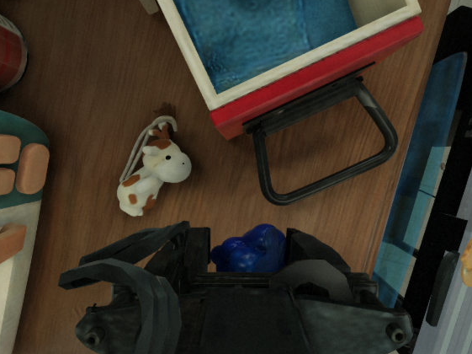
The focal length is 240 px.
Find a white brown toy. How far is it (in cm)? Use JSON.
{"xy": [135, 197], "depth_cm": 17.8}
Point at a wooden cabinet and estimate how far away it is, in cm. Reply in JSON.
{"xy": [150, 7], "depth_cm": 18.2}
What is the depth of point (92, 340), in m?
0.069
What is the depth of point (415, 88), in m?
0.204
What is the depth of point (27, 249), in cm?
18.7
